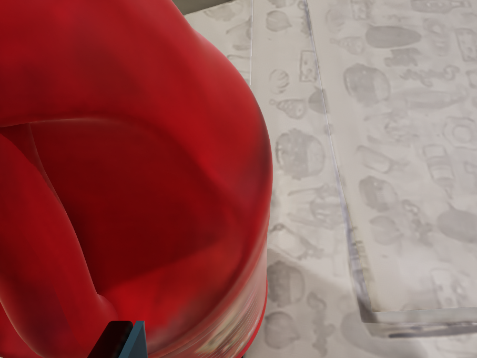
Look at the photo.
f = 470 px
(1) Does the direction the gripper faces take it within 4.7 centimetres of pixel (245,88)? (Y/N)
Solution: N
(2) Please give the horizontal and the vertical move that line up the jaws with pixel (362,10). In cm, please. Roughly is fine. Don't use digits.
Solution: seven centimetres to the right, eleven centimetres up
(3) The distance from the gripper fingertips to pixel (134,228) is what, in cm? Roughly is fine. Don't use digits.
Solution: eight centimetres
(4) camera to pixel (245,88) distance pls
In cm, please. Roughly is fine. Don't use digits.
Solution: sixteen centimetres
